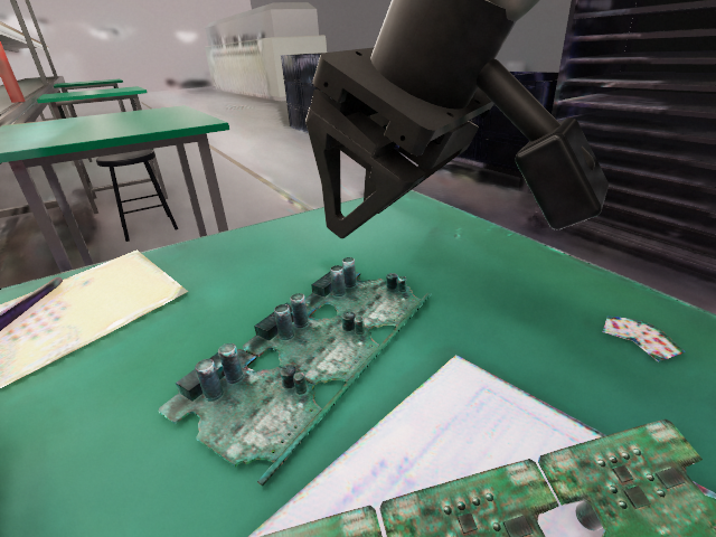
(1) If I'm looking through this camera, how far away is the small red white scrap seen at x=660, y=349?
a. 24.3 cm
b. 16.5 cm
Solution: a
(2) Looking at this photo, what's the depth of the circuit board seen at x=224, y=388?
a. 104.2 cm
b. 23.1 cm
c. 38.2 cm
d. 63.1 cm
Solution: b
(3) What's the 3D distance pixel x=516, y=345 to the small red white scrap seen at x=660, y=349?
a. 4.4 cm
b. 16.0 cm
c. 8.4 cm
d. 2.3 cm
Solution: c
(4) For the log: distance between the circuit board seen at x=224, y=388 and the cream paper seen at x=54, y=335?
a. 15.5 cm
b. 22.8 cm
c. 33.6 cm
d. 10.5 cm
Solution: a
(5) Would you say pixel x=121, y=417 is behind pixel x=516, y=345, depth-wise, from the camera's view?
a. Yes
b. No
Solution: b
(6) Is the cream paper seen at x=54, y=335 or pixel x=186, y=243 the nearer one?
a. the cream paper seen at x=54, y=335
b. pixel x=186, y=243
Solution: a
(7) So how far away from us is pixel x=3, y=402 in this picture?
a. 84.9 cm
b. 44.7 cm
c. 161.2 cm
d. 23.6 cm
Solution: d
